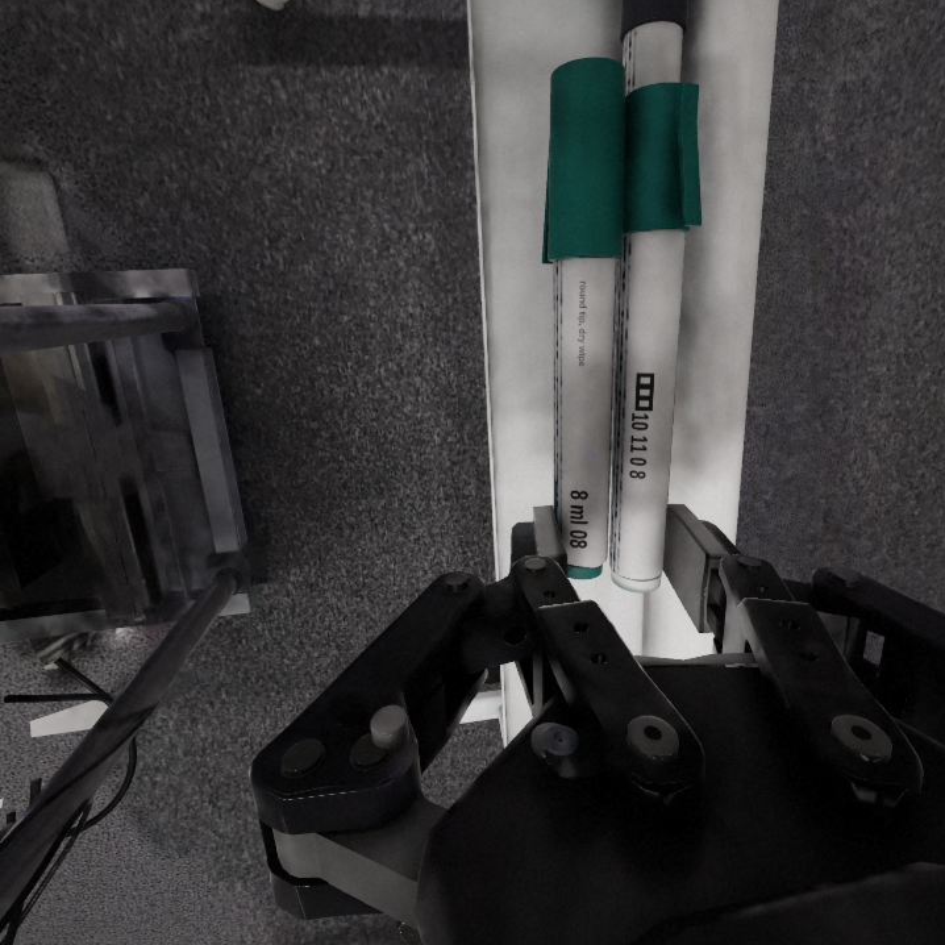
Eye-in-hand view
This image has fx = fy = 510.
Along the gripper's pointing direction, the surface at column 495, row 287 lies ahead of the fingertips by 3.5 centimeters.
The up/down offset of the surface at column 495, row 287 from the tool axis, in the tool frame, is 7.7 centimeters up.
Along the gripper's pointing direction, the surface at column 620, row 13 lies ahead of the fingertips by 4.1 centimeters.
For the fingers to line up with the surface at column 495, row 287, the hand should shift 3.7 centimeters to the left.
